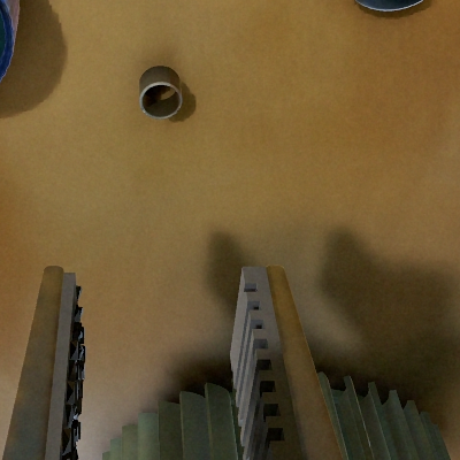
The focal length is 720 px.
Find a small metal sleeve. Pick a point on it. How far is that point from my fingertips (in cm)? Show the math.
Where the fingertips would meet: pixel (162, 313), depth: about 13.2 cm
Small metal sleeve: pixel (169, 77), depth: about 18.0 cm
Forward = object depth - fingertip depth = 18.0 - 13.2 = 4.8 cm
Right of the fingertips: about 0.4 cm
Down from the fingertips: about -5.3 cm
Distance = sqrt(forward^2 + right^2 + down^2) = sqrt(4.8^2 + 0.4^2 + (-5.3)^2) = 7.2 cm
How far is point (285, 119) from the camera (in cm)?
19.5
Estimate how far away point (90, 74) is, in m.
0.185
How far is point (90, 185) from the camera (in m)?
0.210
